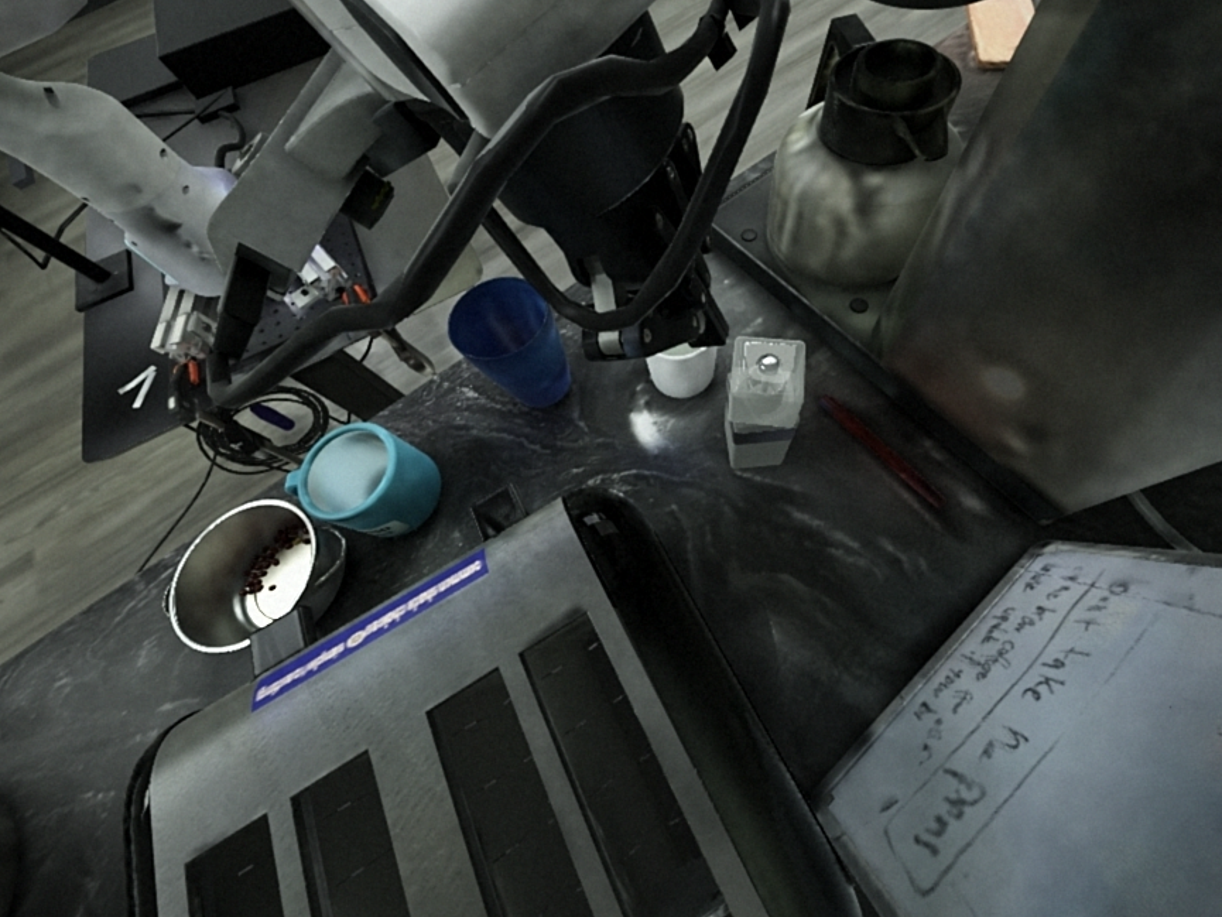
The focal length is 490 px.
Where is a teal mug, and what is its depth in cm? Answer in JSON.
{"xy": [369, 459], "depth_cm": 45.8}
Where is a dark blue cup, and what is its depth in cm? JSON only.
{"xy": [488, 335], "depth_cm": 45.7}
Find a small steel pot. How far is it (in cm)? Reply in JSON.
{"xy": [308, 575], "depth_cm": 39.5}
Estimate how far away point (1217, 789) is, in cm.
19.7
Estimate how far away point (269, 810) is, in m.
0.215
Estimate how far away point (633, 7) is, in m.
0.080
